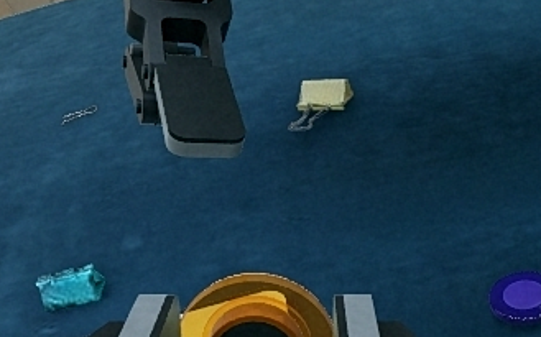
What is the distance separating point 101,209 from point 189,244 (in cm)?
8.6

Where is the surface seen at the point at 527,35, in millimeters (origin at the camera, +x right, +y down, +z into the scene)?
(172, -89, 548)

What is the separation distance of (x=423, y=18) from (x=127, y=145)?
0.237 m

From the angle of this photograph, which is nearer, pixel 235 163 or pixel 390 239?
pixel 390 239

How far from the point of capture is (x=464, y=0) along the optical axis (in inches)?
24.42

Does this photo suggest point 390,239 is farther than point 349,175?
No

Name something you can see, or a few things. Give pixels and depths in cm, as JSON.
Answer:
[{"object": "purple disc", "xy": [518, 304], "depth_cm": 33.9}, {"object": "teal binder clip", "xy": [68, 295], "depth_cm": 43.8}, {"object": "yellow binder clip", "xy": [326, 97], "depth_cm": 53.9}]

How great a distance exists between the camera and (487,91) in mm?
503

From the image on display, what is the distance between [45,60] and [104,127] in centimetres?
18.9

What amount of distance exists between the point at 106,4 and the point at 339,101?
1.326ft

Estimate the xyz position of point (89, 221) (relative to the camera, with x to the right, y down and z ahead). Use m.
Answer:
(-0.111, 0.033, 0.508)

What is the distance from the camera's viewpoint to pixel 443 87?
0.521m

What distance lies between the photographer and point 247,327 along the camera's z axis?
14.6cm

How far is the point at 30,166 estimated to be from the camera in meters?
0.594

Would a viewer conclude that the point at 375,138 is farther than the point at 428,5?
No

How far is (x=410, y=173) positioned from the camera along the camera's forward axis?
453 mm

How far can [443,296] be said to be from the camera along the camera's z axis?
1.199ft

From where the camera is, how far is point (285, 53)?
0.632 meters
